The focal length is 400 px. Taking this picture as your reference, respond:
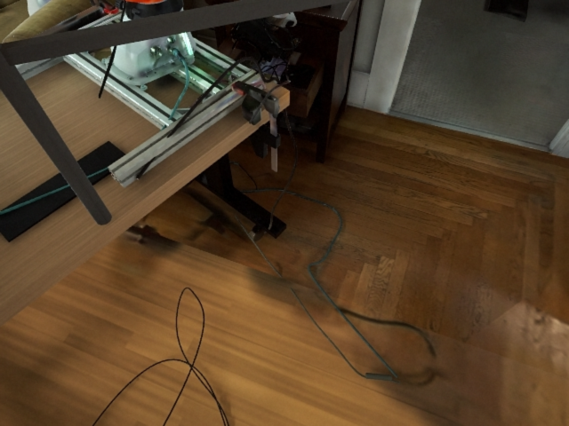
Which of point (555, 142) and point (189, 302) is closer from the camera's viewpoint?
point (189, 302)

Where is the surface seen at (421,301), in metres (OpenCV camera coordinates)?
(0.490, 0.315, 1.420)

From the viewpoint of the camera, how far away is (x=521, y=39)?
2.319 meters

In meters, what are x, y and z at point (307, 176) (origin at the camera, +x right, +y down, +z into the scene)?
(0.100, -0.162, 1.753)

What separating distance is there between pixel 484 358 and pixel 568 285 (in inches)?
18.05

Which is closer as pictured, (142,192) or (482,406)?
(142,192)

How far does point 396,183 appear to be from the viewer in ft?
5.666

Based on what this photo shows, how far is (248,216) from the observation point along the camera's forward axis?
59.17 inches

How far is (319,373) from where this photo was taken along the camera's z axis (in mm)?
1283

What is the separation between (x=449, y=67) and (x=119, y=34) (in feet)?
6.875

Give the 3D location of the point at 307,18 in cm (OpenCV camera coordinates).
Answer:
(7.1, -61.2, 124.8)

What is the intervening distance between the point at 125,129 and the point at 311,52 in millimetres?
742

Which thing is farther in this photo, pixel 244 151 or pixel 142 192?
pixel 244 151

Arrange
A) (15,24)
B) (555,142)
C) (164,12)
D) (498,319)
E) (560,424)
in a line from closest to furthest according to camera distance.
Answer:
(164,12)
(560,424)
(498,319)
(15,24)
(555,142)

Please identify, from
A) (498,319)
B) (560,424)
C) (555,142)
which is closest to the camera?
(560,424)

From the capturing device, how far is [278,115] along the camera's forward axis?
1.764 metres

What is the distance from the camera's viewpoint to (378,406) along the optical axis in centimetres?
122.6

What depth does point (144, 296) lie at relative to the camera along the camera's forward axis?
4.707 ft

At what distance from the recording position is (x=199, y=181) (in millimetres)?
1599

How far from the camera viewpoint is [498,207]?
1651 millimetres

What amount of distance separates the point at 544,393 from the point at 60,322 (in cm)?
160.4

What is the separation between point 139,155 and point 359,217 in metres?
1.027

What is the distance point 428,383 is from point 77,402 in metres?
1.098
